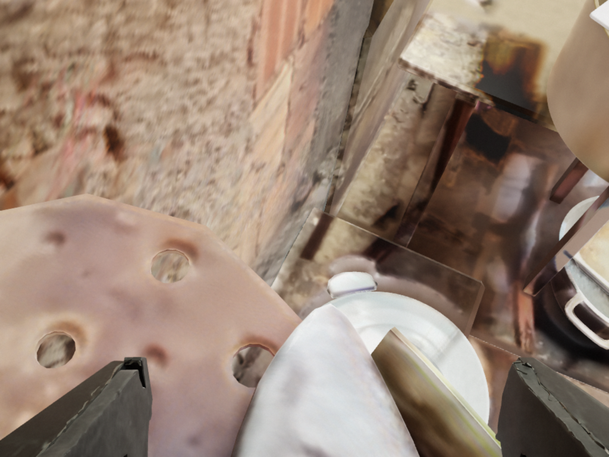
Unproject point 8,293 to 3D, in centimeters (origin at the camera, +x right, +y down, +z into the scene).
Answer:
(-6.4, 1.4, 13.8)

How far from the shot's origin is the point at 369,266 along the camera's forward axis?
50.81 inches

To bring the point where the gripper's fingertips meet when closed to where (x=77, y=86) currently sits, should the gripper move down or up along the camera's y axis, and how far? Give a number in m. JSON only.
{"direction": "up", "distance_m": 0.099}

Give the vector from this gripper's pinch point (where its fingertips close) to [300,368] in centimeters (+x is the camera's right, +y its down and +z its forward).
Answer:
(-0.3, -0.1, 1.1)

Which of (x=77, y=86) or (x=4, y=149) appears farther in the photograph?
(x=77, y=86)

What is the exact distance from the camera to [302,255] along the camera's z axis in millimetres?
1289

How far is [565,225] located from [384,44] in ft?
2.386

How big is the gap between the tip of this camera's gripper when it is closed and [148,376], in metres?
0.027

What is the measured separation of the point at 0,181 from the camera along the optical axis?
30.9cm

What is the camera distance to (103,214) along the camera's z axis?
0.152 metres

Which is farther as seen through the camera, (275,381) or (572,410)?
(275,381)

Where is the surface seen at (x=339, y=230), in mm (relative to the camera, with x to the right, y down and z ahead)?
(72, 4, 1327)

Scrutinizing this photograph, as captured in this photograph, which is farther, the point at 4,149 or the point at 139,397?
the point at 4,149

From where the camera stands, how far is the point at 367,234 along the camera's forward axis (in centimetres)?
132.8

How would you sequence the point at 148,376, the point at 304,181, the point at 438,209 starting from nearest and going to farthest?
the point at 148,376
the point at 304,181
the point at 438,209

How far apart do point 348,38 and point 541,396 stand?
0.954m

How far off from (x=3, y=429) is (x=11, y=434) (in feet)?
0.195

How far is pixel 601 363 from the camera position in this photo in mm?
1608

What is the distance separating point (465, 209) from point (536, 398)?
5.903 ft

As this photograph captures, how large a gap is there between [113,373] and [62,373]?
4.7 centimetres

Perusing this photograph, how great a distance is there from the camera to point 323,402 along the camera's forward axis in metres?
0.103

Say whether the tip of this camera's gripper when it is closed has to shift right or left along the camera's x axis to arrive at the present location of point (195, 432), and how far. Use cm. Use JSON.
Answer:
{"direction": "left", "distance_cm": 2.4}

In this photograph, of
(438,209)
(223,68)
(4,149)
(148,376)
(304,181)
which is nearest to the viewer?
(148,376)

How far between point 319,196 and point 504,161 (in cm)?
82.5

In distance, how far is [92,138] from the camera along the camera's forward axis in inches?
14.81

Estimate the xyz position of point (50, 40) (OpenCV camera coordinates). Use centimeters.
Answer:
(-11.9, -8.8, 29.9)

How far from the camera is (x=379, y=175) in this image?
72.95 inches
